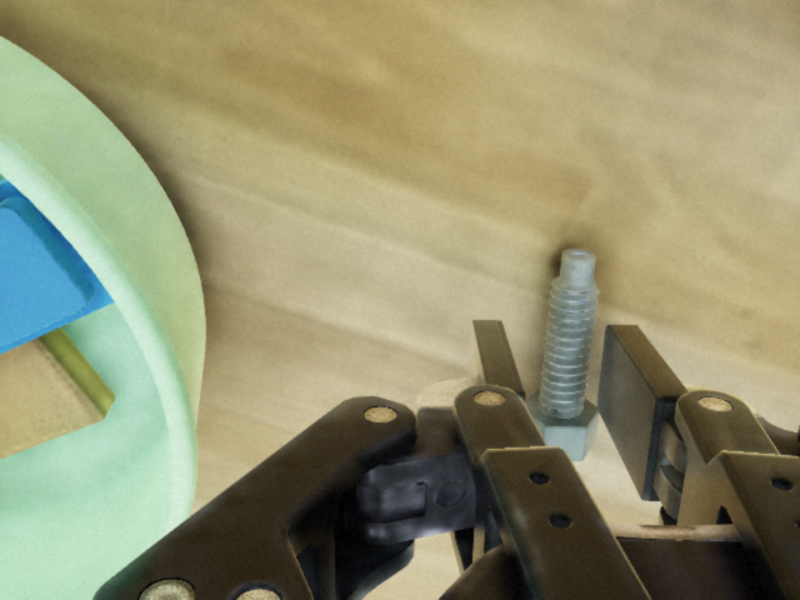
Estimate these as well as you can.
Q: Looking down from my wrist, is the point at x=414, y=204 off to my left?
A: yep
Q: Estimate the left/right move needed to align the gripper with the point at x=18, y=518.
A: The lateral offset of the point at x=18, y=518 from the gripper fingertips is 13.7 centimetres left.
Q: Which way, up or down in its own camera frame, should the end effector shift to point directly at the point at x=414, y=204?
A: The gripper, to aim squarely at the point at x=414, y=204, must move in the image up.
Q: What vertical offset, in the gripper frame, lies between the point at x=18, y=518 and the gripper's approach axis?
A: The up/down move of the end effector in its own frame that lines it up with the point at x=18, y=518 is 5.2 centimetres down.
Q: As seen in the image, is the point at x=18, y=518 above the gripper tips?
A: Nope.
